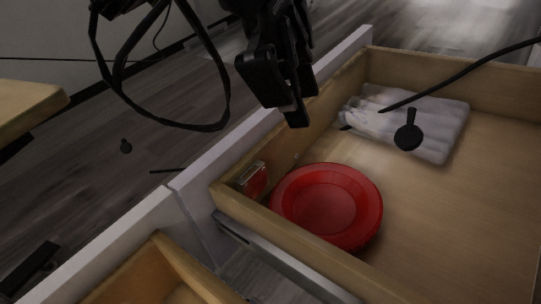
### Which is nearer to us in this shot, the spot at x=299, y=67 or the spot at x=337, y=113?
The spot at x=299, y=67

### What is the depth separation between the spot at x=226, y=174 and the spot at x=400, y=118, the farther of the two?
About 11.2cm

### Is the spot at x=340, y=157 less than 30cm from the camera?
No

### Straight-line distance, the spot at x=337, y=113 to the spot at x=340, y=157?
About 9.8cm

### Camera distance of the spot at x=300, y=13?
About 29.9cm

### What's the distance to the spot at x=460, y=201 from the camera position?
About 34.5cm

